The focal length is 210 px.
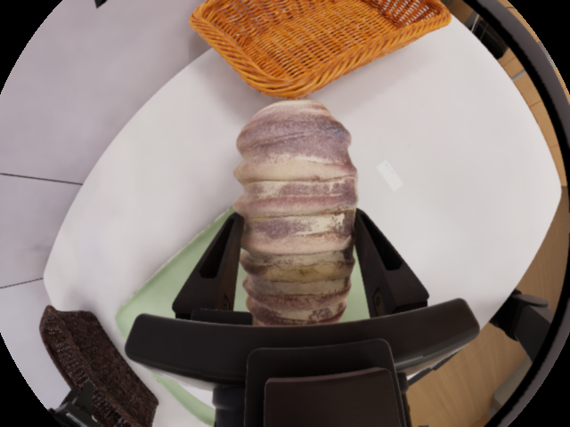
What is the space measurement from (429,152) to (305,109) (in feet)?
0.648

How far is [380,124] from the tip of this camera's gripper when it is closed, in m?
0.173

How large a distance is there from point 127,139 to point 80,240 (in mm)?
218

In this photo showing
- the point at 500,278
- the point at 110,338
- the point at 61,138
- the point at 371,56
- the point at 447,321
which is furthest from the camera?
the point at 110,338

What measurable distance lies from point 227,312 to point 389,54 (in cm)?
34.0

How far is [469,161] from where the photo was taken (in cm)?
20.3

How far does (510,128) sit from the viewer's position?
0.190 metres

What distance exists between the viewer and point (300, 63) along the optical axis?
8.41 inches

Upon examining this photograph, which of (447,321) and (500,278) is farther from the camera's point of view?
(500,278)

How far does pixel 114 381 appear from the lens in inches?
7.60

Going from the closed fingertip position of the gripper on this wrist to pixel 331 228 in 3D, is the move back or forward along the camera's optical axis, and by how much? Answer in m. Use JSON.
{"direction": "back", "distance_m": 0.022}

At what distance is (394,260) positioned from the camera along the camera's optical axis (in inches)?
3.37

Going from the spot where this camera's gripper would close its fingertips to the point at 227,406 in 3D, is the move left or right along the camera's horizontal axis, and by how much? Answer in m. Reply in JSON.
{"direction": "left", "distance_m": 0.020}

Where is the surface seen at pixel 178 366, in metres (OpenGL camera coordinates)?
(-0.025, -0.036, -0.037)

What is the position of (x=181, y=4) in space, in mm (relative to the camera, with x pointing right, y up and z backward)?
(-127, 256, -147)

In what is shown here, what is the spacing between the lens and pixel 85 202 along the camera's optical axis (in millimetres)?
265

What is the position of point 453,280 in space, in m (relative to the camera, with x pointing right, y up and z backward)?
(0.218, -0.087, -0.204)

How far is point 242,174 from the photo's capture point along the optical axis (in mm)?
106

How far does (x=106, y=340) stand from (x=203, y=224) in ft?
1.087

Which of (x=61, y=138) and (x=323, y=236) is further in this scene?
(x=61, y=138)

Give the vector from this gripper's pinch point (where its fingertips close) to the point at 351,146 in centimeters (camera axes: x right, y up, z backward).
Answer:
(6.7, 7.5, -9.4)

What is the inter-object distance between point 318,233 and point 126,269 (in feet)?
1.004

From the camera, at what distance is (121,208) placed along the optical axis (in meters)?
0.253

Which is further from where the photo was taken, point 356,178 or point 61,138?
point 61,138

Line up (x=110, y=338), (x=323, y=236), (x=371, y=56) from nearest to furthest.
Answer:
(x=323, y=236) < (x=371, y=56) < (x=110, y=338)

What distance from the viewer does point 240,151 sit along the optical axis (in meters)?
0.113

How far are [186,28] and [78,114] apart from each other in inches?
7.38
